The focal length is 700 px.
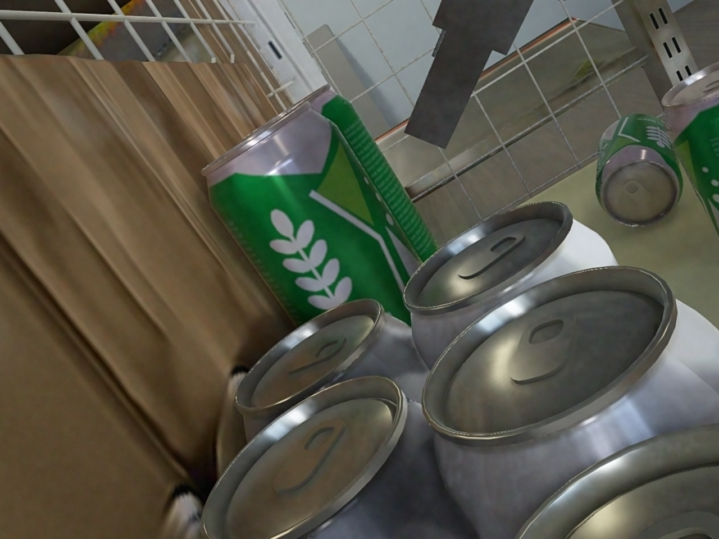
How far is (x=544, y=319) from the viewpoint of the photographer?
0.498ft

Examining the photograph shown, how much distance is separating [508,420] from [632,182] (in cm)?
44.1

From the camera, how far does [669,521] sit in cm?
8.8

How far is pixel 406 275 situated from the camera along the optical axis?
29.2 cm

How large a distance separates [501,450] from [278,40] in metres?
0.634

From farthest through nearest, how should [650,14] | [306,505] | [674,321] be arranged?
1. [650,14]
2. [306,505]
3. [674,321]

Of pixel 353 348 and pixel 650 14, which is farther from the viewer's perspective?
pixel 650 14

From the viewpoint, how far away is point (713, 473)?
3.65 inches

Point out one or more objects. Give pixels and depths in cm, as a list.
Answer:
- green can (642, 152): 51.9 cm
- wire mesh panel (68, 17): 27.9 cm

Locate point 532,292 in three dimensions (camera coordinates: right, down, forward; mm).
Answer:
(40, 5, 164)

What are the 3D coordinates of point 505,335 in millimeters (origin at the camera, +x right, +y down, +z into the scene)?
(33, 15, 159)

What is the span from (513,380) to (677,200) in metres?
0.446

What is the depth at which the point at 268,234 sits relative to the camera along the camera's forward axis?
27.7 centimetres

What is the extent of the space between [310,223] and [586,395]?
16.6 centimetres

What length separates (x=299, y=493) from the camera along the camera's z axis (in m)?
0.150

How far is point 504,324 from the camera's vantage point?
0.166 metres

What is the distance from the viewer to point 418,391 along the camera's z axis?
200 mm

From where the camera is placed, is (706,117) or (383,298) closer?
(383,298)
